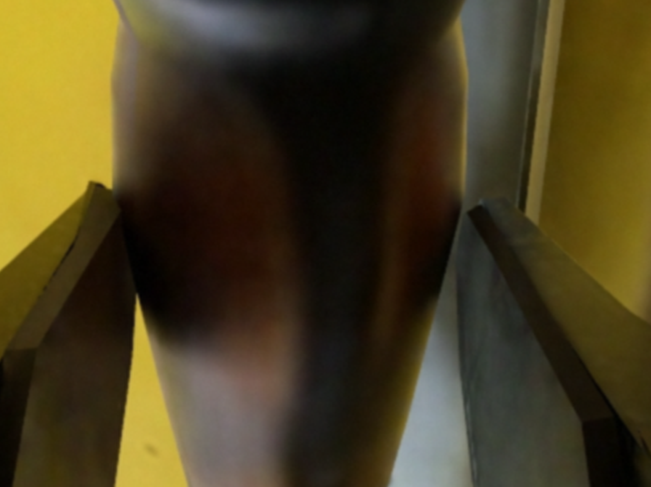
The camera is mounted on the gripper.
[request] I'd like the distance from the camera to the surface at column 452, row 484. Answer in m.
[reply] 0.211m from the camera.
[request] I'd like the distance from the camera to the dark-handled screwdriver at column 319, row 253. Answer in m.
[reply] 0.123m from the camera.
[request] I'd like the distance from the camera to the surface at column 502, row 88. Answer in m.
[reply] 0.170m from the camera.
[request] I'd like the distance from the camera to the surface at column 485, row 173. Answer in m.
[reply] 0.178m from the camera.
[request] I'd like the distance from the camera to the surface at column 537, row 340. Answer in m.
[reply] 0.102m from the camera.
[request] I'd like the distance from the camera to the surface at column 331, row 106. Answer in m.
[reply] 0.115m from the camera.
